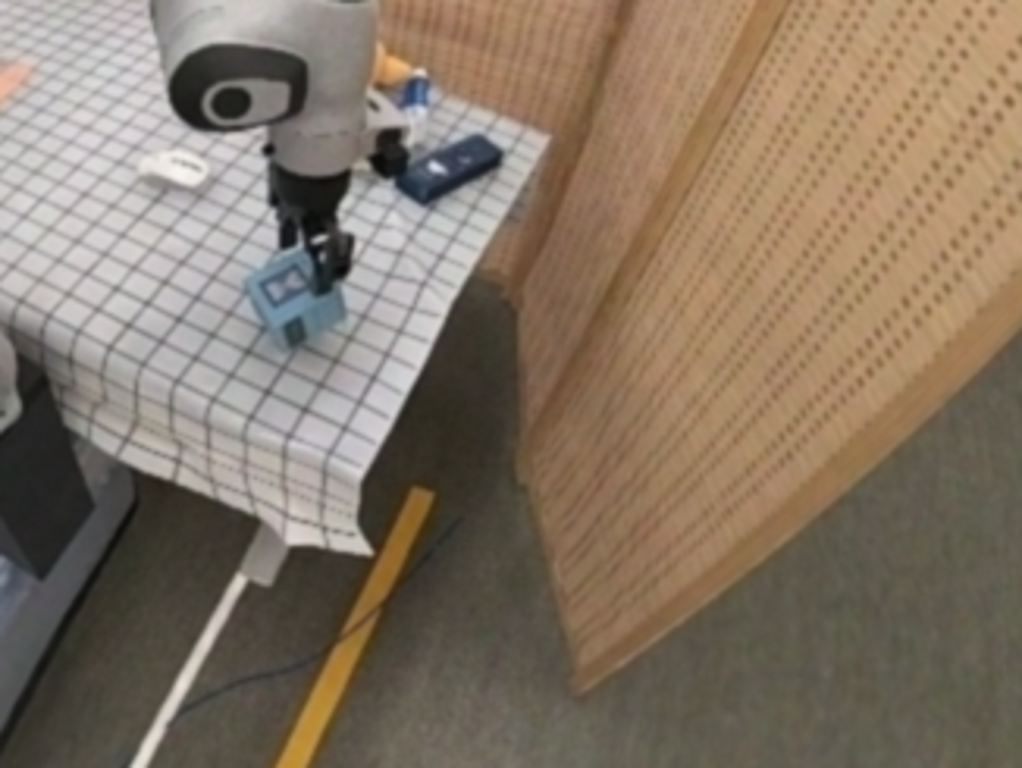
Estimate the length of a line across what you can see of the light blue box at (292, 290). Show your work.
True span ≈ 9.4 cm
Opposite edges: (275, 260), (318, 335)
Span in pixels = sqrt((318 - 275)^2 + (335 - 260)^2) = 86 px
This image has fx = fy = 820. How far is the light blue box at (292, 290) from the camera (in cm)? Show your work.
Depth = focal length * true span / span in pixels = 820 * 9.4 / 86 = 89.6 cm
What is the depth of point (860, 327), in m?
0.78
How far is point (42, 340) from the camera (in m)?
0.87
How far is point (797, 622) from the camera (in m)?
1.65
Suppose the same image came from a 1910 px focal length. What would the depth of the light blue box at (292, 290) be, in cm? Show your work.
Depth = focal length * true span / span in pixels = 1910 * 9.4 / 86 = 208.8 cm
